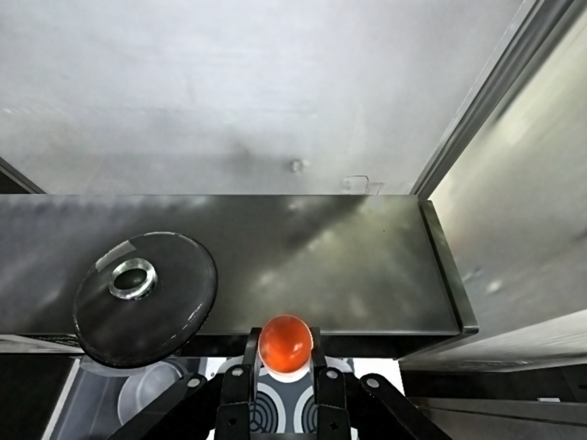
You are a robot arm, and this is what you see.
Of the shaker at 288,363 and the glass pot lid at 170,299, the one with the larger depth is the glass pot lid.
Weighing the point at 386,426 against the point at 256,341 for camera distance, the nearer is the point at 386,426.
The point at 526,430 sits 550 mm from the camera.
The distance between the lens and the point at 137,350 is 191 mm.
Of the point at 371,384 and the point at 173,375, the camera is farther from the point at 173,375.
